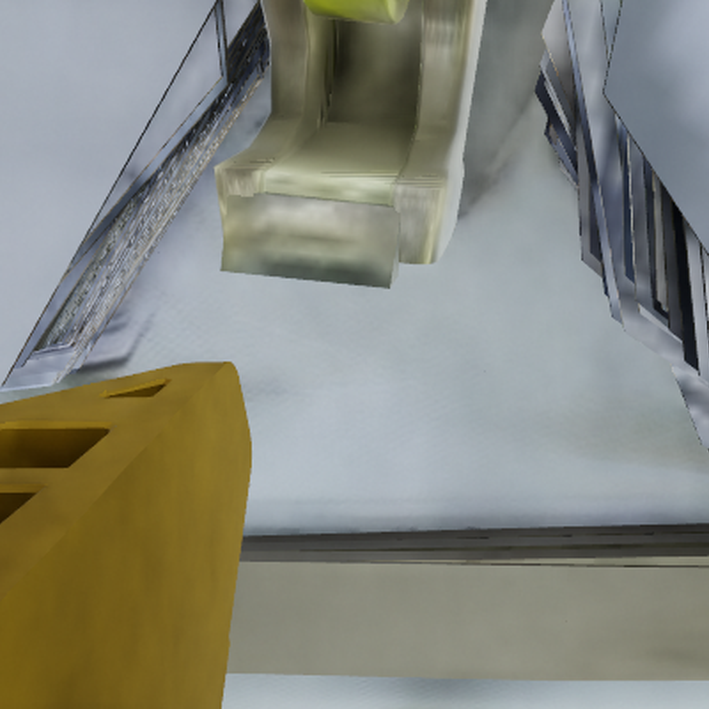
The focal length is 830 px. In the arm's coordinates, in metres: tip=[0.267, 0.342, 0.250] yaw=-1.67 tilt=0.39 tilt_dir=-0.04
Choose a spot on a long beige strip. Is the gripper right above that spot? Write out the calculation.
Long beige strip: at (346, 626)
Spot straight below the gripper: (485, 209)
Offset right in the picture ≈ -0.057 m
Offset up in the picture ≈ -0.166 m
Picture right, in the arm's axes = (cos(yaw), sin(yaw)) = (cos(-1.67), sin(-1.67)) = (-0.099, -0.995)
Picture up, in the arm's axes = (-sin(yaw), cos(yaw)) = (0.995, -0.099)
Move = offset right × picture right + offset up × picture up = -0.057 × (-0.099, -0.995) + (-0.166) × (0.995, -0.099) = (-0.160, 0.073) m
Goal = tip + move = (0.267, 0.342) + (-0.160, 0.073) = (0.107, 0.415) m
Length of the move = √((-0.160)² + 0.073²) = 0.176 m
Lined up (within 0.02 m)? 0.176 ≥ 0.02, so no
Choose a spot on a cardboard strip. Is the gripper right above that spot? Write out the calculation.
Cardboard strip: at (445, 545)
Spot straight below the gripper: (485, 209)
Offset right in the picture ≈ -0.017 m
Offset up in the picture ≈ -0.136 m
Picture right, in the arm's axes = (cos(yaw), sin(yaw)) = (cos(-1.67), sin(-1.67)) = (-0.099, -0.995)
Picture up, in the arm's axes = (-sin(yaw), cos(yaw)) = (0.995, -0.099)
Move = offset right × picture right + offset up × picture up = -0.017 × (-0.099, -0.995) + (-0.136) × (0.995, -0.099) = (-0.134, 0.030) m
Goal = tip + move = (0.267, 0.342) + (-0.134, 0.030) = (0.133, 0.372) m
Length of the move = √((-0.134)² + 0.030²) = 0.137 m
Lined up (within 0.02 m)? 0.137 ≥ 0.02, so no
